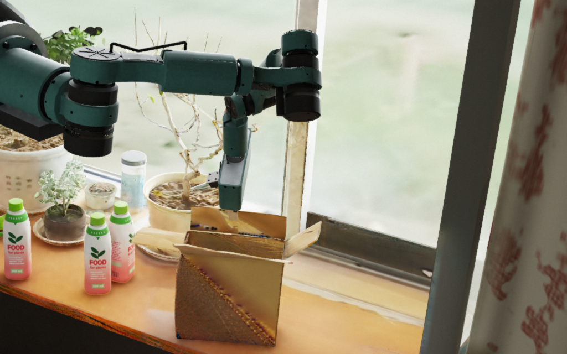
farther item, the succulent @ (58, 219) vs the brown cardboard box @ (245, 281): succulent
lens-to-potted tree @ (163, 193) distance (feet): 8.7
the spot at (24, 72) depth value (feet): 5.7
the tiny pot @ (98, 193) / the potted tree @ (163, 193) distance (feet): 1.0
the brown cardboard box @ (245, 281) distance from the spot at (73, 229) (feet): 1.9
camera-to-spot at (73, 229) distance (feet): 8.7
